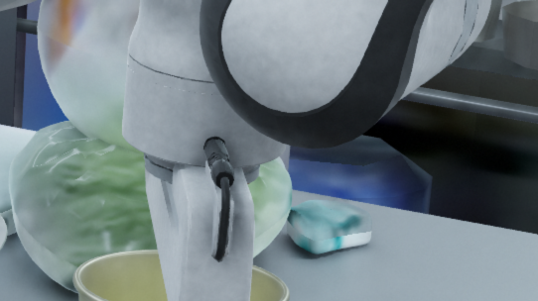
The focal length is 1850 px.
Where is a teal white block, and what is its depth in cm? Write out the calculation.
Pixel: (344, 228)
Edges: (286, 229), (372, 222)
Size in the image = √((372 − 286)² + (229 − 222)²) = 86 px
Actual size ≈ 9.6 cm
Distance = focal length × actual size ÷ size in the image = 1850 × 9.6 ÷ 86 = 206.5 cm
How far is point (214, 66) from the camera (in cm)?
83.2
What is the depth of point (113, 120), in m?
1.908
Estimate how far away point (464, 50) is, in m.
0.911
